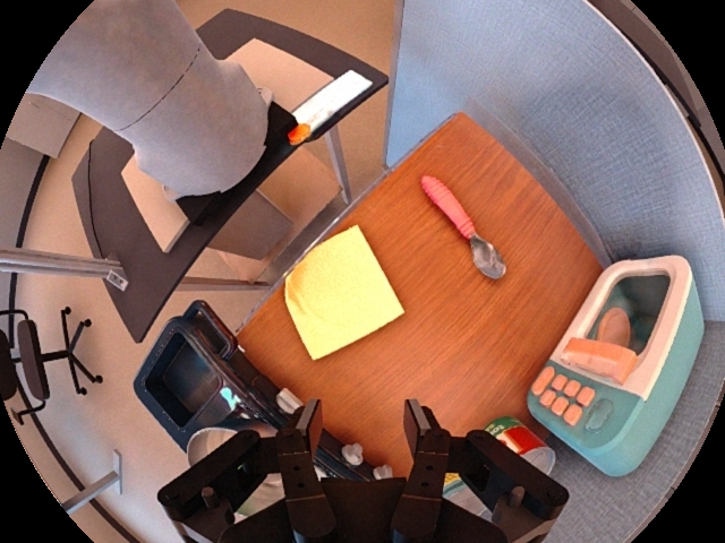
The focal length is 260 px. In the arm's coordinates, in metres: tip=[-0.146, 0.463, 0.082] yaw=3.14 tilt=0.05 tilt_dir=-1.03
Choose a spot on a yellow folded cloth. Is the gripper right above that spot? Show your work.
Yellow folded cloth: pixel (350, 294)
Spot straight below the gripper: (366, 360)
Gap right in the picture ≈ -0.015 m
Gap up in the picture ≈ 0.070 m
Picture right, in the arm's axes = (cos(yaw), sin(yaw)) = (cos(3.14), sin(3.14)) = (-1.000, 0.002)
Picture up, in the arm's axes = (-sin(yaw), cos(yaw)) = (-0.002, -1.000)
Move = gap right · picture right + gap up · picture up = -0.015 · (-1.000, 0.002) + 0.070 · (-0.002, -1.000) = (0.015, -0.070) m
Goal = tip + move = (-0.146, 0.463) + (0.015, -0.070) = (-0.131, 0.393) m
Distance to move = √(0.015² + (-0.070)²) = 0.072 m
Lined up (within 0.02 m)? 0.072 ≥ 0.02, so no
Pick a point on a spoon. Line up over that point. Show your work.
Spoon: pixel (485, 252)
Spot straight below the gripper: (366, 360)
Gap right in the picture ≈ 0.131 m
Gap up in the picture ≈ 0.113 m
Picture right, in the arm's axes = (cos(yaw), sin(yaw)) = (cos(3.14), sin(3.14)) = (-1.000, 0.002)
Picture up, in the arm's axes = (-sin(yaw), cos(yaw)) = (-0.002, -1.000)
Move = gap right · picture right + gap up · picture up = 0.131 · (-1.000, 0.002) + 0.113 · (-0.002, -1.000) = (-0.131, -0.113) m
Goal = tip + move = (-0.146, 0.463) + (-0.131, -0.113) = (-0.277, 0.350) m
Distance to move = √((-0.131)² + (-0.113)²) = 0.173 m
Lined up already (within 0.02 m)? 0.173 ≥ 0.02, so no
